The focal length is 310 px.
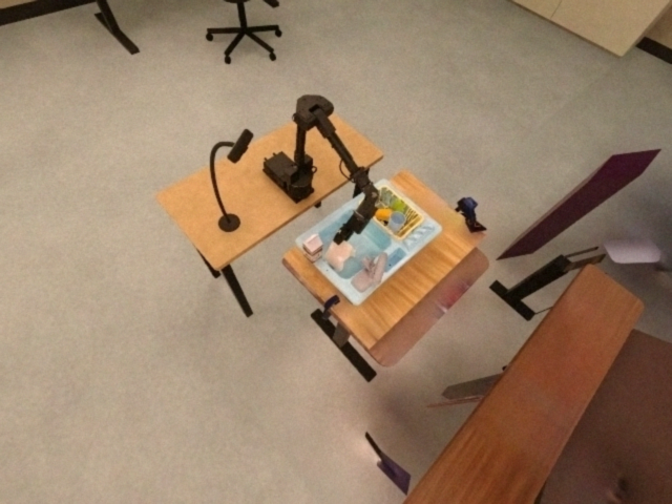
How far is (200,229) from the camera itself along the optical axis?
1048mm

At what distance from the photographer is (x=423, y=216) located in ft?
3.287

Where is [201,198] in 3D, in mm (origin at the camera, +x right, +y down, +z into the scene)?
(-475, -187, 1107)

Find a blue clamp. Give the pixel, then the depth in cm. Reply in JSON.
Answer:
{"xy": [467, 204], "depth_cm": 106.8}

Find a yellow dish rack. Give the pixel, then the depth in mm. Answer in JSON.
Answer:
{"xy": [405, 231], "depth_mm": 1006}

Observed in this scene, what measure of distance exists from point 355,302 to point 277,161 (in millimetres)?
608

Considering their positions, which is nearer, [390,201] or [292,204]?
[390,201]

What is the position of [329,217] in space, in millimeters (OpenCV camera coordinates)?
(-21, -106, 978)

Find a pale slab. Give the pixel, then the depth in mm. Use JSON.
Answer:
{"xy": [339, 253], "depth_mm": 911}

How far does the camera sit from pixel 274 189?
1154 millimetres

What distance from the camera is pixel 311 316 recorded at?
5.148ft

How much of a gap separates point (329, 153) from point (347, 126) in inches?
7.22

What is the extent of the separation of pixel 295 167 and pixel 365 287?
1.512ft

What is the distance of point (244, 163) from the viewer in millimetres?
1202

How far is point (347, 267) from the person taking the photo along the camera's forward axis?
963mm

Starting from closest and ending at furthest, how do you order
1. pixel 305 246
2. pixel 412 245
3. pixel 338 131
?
pixel 305 246
pixel 412 245
pixel 338 131

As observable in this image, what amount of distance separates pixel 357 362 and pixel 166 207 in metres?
1.035

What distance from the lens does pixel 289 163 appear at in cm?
114.0

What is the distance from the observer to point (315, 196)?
115.4 centimetres

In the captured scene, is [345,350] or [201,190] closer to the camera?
[201,190]
